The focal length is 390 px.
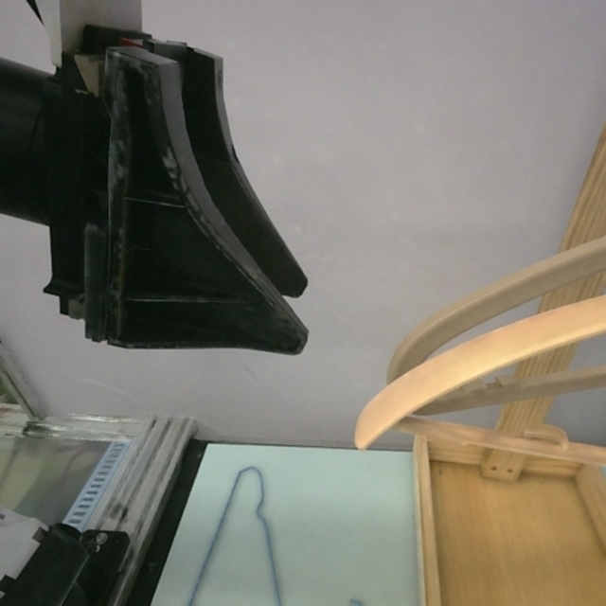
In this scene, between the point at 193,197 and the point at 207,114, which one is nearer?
the point at 193,197

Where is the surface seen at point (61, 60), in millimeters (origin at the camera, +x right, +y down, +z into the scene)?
(-67, -67, 107)

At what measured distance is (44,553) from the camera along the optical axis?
0.363m

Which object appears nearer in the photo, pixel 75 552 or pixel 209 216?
pixel 209 216

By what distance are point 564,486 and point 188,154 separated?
0.663 m

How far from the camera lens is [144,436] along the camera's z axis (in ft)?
2.238

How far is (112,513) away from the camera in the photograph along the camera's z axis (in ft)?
1.840

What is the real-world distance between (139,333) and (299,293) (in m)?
0.089

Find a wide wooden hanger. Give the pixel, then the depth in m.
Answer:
(520, 346), 0.136 m

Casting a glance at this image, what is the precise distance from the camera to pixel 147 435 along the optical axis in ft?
2.256

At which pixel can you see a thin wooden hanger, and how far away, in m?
[499, 296], 0.184 m

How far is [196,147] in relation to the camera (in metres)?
0.177

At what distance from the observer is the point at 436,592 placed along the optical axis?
1.342 ft

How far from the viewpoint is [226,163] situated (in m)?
0.179

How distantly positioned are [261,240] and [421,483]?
1.486 ft

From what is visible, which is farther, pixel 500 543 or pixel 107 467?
pixel 107 467

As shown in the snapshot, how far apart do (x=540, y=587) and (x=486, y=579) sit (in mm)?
59

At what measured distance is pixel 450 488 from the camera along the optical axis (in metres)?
0.555

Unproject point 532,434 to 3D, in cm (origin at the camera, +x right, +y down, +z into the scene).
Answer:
(9.5, 5.4, 16.0)
